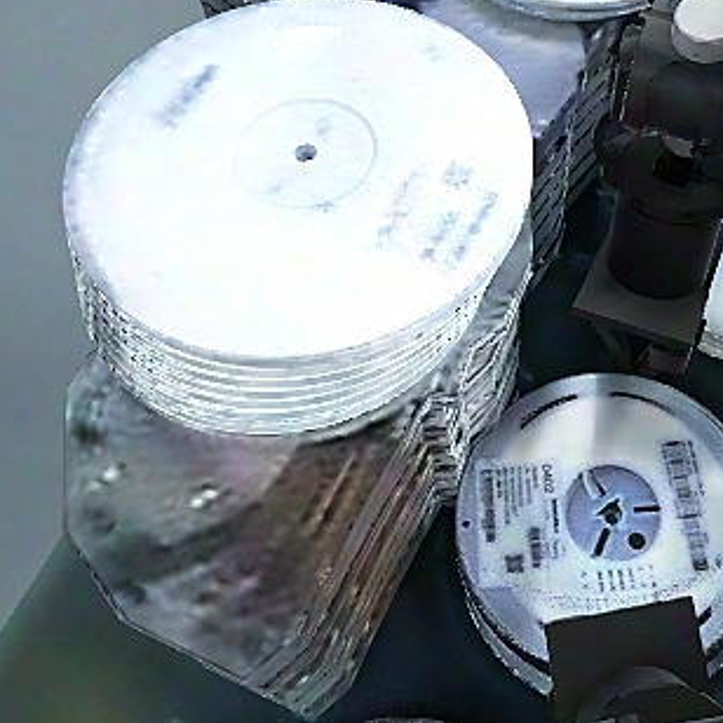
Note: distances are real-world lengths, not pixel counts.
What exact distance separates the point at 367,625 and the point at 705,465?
207mm

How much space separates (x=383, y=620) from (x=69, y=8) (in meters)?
1.632

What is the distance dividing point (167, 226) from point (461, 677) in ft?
0.994

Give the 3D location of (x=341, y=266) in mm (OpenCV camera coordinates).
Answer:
(-5, -36, 336)

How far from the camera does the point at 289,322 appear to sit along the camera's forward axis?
32.9 centimetres

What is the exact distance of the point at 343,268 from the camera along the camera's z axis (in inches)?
13.21

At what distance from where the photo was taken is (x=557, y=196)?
1.830ft

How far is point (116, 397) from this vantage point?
420 millimetres

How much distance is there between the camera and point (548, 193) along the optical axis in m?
0.540

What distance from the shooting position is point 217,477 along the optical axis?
0.397 m

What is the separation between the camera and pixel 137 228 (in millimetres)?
354

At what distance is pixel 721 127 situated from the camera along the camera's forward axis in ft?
1.211

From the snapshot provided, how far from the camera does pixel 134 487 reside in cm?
40.1

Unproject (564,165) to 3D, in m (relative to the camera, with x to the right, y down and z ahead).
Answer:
(0.125, -0.121, 0.542)

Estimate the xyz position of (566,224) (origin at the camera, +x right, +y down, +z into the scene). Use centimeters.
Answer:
(14.8, -10.0, 63.9)
